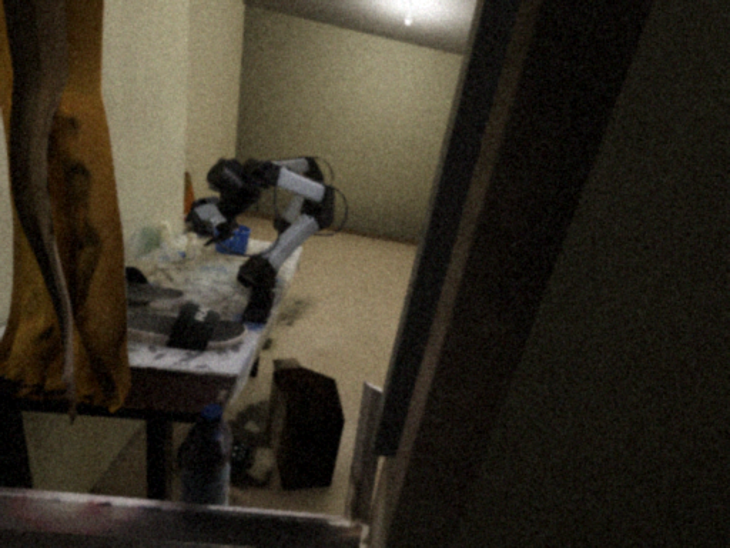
**Question:** Could you check which is nearer to the camera, the dark brown box located at (292, 425) or the slide sandal located at (178, 334)?
**Answer:** slide sandal

**Question:** Find the distance between the spot at pixel (496, 497) and the camera. [mm] Leave out the unit.
**Answer:** 548

**Question:** Work out how far the spot at pixel (141, 320) is from the camera's viewpoint. [mm] Leave out the unit.
**Answer:** 830

**Question:** So is the spot at pixel (589, 410) further from the camera than 200 millimetres, would you say? Write 1 for yes and 0 for no.
**Answer:** 1

**Question:** Check: the clear water bottle located at (206, 461) nearer than 800 millimetres to camera? Write 1 for yes and 0 for no.
**Answer:** 1

**Question:** Let me know the depth of the spot at pixel (439, 174). [mm] Leave out the unit.
**Answer:** 373

**Question:** What depth does the camera see the spot at pixel (687, 87) at, in mm? Leave out the unit.
**Answer:** 366

